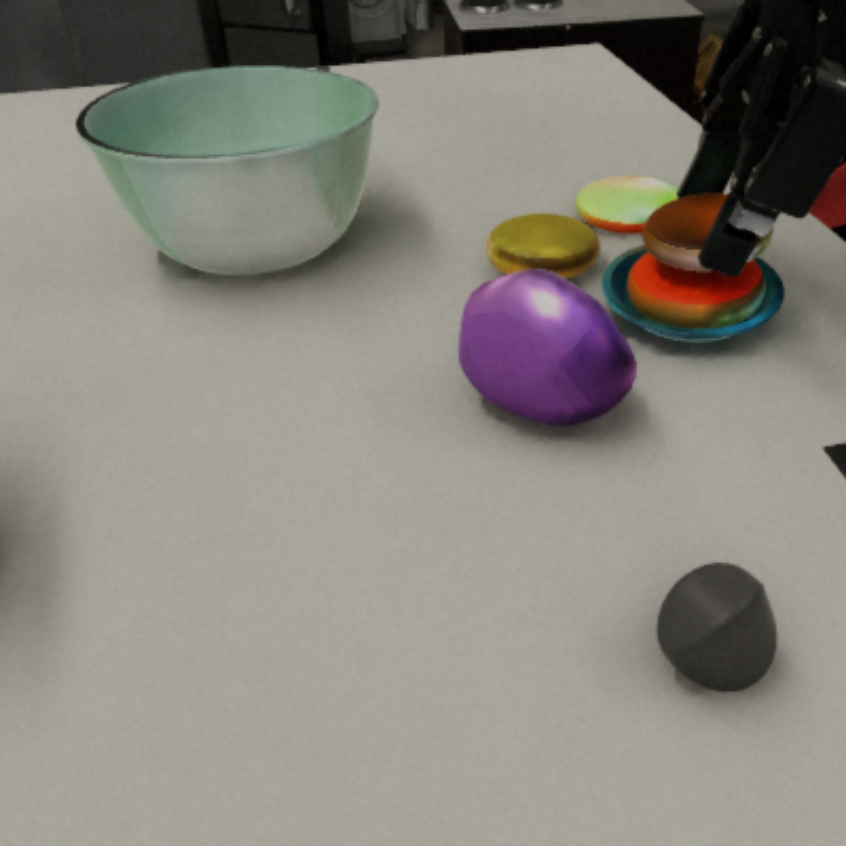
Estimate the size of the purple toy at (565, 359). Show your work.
Physical size: about 8.0 cm
Edges: (463, 308), (628, 391)
Size in pixels = sqrt((628 - 463)^2 + (391 - 308)^2) = 185 px
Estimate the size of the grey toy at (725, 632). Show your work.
Physical size: about 4.3 cm
Edges: (676, 583), (767, 674)
Size in pixels = sqrt((767 - 676)^2 + (674 - 583)^2) = 129 px
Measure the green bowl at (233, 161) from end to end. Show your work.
Physical size: about 13.8 cm
Edges: (101, 170), (367, 170)
Size in pixels = 367 - 101 = 266 px
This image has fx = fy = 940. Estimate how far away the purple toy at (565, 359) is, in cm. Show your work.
Distance from the camera = focal length * physical size / size in pixels = 940 * 8.0 / 185 = 40.6 cm
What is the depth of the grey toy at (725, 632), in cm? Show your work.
Distance from the camera = focal length * physical size / size in pixels = 940 * 4.3 / 129 = 31.3 cm
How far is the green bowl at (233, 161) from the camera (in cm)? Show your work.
Distance from the camera = focal length * physical size / size in pixels = 940 * 13.8 / 266 = 48.8 cm
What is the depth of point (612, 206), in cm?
58.2
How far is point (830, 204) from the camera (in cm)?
116.3
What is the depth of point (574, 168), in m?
0.66
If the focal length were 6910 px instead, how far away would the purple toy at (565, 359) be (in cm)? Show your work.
Distance from the camera = focal length * physical size / size in pixels = 6910 * 8.0 / 185 = 298.8 cm
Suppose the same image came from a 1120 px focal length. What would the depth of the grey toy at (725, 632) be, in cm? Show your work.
Distance from the camera = focal length * physical size / size in pixels = 1120 * 4.3 / 129 = 37.3 cm
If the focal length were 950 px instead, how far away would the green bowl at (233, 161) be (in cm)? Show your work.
Distance from the camera = focal length * physical size / size in pixels = 950 * 13.8 / 266 = 49.3 cm
